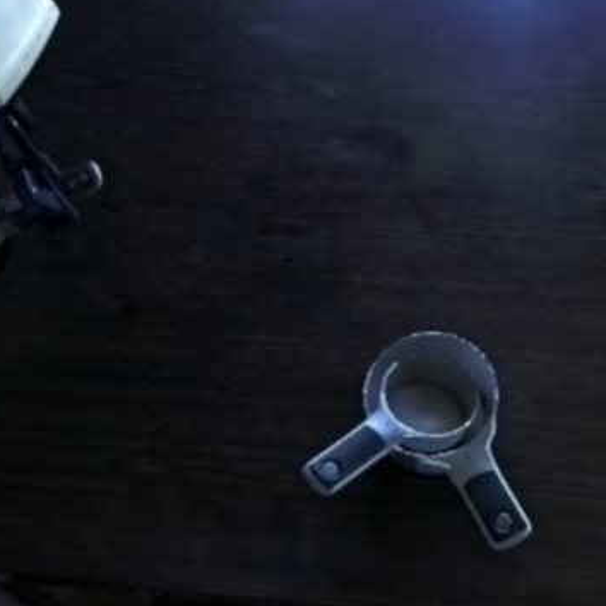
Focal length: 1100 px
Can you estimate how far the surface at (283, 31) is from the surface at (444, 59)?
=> 14.2 centimetres.
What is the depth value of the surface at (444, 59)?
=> 88.9 centimetres.
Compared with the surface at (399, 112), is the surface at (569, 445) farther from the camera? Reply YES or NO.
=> NO.
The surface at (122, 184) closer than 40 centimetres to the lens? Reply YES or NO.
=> NO.
